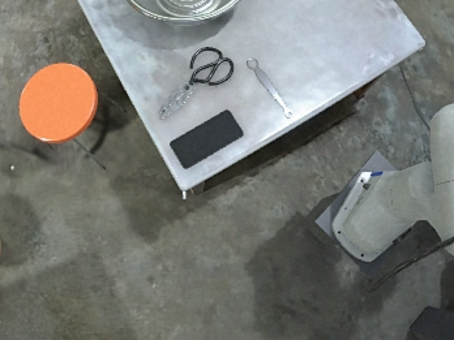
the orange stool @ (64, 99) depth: 113 cm
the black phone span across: 8 cm
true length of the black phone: 17 cm
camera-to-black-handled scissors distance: 96 cm
